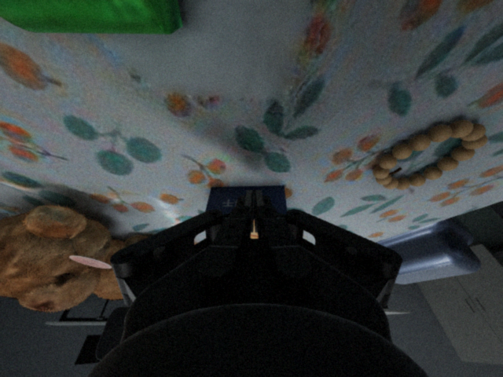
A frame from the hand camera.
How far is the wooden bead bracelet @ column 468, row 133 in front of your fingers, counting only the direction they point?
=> 0.9 centimetres or so.
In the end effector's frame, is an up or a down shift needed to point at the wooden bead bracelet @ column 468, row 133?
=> Move up.
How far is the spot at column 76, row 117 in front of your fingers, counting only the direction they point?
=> 0.7 centimetres or so.
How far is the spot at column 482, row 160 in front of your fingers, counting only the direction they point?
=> 4.4 centimetres or so.
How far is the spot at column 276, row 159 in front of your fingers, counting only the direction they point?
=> 3.6 centimetres or so.
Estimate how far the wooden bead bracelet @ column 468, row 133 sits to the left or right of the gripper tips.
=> About 17.7 centimetres to the right, I think.
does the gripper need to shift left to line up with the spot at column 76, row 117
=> Yes
